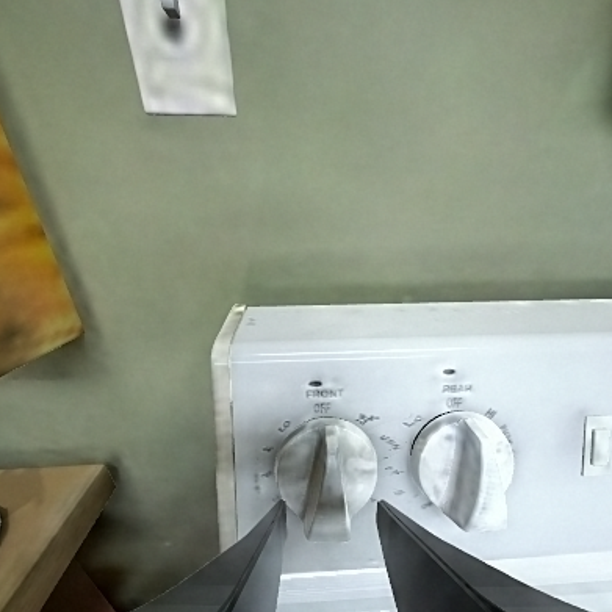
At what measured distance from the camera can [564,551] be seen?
0.143 metres

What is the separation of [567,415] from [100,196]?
1.196 feet

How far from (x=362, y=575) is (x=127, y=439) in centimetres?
31.2

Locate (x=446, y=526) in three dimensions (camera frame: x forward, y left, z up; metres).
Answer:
(0.140, -0.080, -0.123)

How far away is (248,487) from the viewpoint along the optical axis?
0.448 ft

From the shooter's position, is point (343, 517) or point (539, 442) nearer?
point (343, 517)

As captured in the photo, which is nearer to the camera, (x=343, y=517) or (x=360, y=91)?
(x=343, y=517)

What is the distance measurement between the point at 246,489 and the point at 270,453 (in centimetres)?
2.4

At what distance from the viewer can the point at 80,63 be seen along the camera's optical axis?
17.8 centimetres

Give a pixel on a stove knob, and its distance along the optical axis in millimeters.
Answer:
[321, 493], 109 millimeters

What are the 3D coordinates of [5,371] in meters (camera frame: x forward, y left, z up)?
(0.198, 0.228, -0.049)

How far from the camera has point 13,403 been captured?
30.8 cm

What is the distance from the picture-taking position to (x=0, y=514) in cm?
28.8

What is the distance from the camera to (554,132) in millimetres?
199

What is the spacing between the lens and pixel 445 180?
0.702 ft

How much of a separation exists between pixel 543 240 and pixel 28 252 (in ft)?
1.544

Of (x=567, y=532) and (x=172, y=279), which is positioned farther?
(x=172, y=279)

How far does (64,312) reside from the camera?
0.247 meters
